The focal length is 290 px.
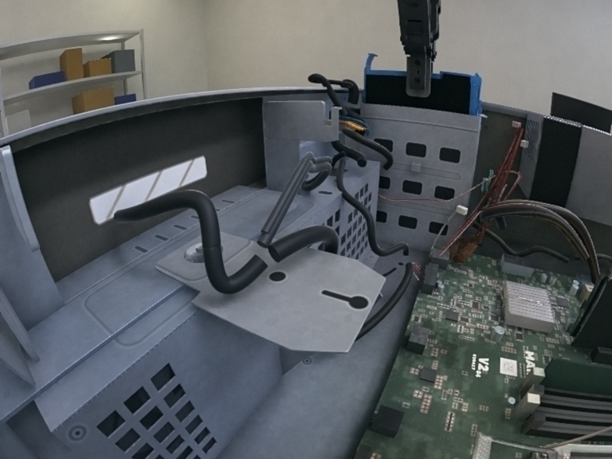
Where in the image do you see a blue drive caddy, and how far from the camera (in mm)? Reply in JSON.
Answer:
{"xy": [445, 90], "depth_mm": 226}

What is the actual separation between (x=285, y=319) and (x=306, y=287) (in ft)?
0.056

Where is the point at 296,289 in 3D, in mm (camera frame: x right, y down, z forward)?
(-3, 20, 98)

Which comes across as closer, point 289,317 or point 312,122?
point 289,317

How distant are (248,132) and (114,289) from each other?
14.2 centimetres

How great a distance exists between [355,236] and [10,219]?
22.9cm

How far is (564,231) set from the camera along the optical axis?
182mm

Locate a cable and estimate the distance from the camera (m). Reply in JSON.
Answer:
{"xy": [331, 240], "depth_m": 0.120}

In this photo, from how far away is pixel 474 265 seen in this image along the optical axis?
24.5 cm

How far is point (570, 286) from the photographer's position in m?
0.200

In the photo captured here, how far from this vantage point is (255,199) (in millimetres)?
177

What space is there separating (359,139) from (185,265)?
153 mm

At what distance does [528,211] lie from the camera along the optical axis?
19.3 centimetres

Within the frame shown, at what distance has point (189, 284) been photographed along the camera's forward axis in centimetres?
10.0

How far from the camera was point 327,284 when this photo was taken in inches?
3.94

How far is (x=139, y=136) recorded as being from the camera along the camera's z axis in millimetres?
125

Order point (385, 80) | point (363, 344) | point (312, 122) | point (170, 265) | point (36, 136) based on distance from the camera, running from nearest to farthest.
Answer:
point (36, 136), point (170, 265), point (312, 122), point (363, 344), point (385, 80)

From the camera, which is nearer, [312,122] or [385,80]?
[312,122]

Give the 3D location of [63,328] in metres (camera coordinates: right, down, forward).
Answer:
(-0.086, 0.035, 0.075)
